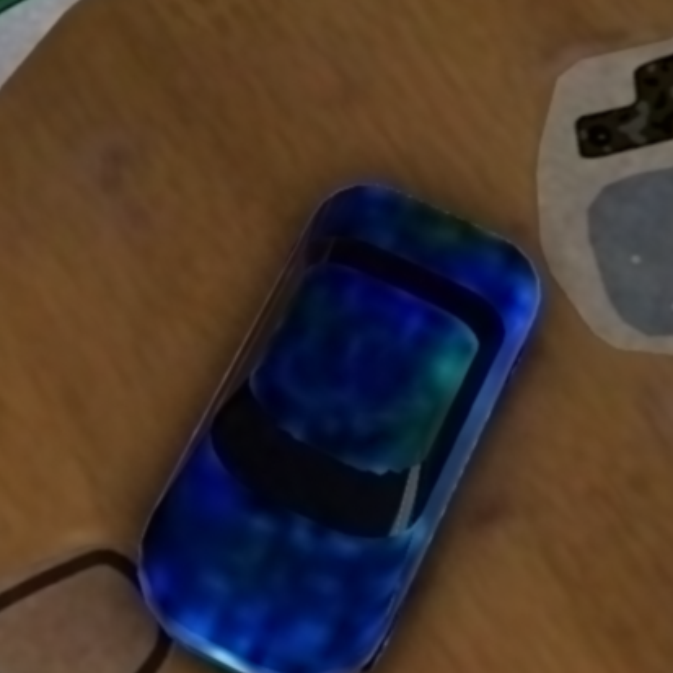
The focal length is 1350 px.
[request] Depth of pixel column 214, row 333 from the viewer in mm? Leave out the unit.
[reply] 187
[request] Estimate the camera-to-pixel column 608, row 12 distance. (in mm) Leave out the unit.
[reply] 205
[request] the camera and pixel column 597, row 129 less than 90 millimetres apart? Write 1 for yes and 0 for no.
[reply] 0
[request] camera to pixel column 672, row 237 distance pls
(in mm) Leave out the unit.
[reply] 192
